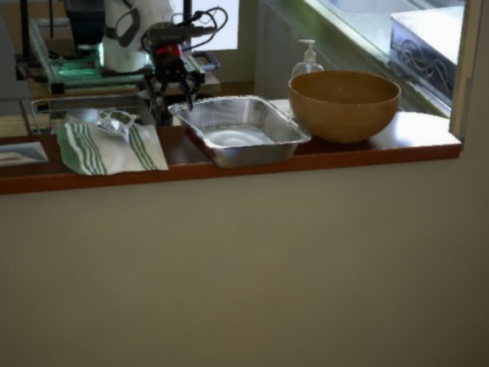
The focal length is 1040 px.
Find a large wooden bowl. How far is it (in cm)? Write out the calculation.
Location: (340, 119)
Edges: (291, 107), (398, 107)
Size in pixels = 398 - 291 = 107 px
True size ≈ 25.8 cm
Distance from the camera = focal length × true size / size in pixels = 1040 × 25.8 / 107 = 250.8 cm
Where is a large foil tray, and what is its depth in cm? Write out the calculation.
Location: (222, 123)
Edges: (186, 137), (296, 123)
Size in pixels = √((296 - 186)² + (137 - 123)²) = 111 px
True size ≈ 26.8 cm
Distance from the camera = focal length × true size / size in pixels = 1040 × 26.8 / 111 = 251.1 cm
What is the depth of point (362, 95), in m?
2.697
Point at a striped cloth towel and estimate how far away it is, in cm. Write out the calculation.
Location: (80, 144)
Edges: (61, 149), (162, 149)
Size in pixels = 162 - 61 = 101 px
True size ≈ 23.8 cm
Distance from the camera = focal length × true size / size in pixels = 1040 × 23.8 / 101 = 245.1 cm
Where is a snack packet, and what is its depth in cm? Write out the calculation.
Location: (111, 118)
Edges: (96, 120), (128, 129)
Size in pixels = √((128 - 96)² + (129 - 120)²) = 33 px
True size ≈ 8.3 cm
Distance from the camera = focal length × true size / size in pixels = 1040 × 8.3 / 33 = 261.6 cm
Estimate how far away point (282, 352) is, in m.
2.790
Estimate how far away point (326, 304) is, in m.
2.762
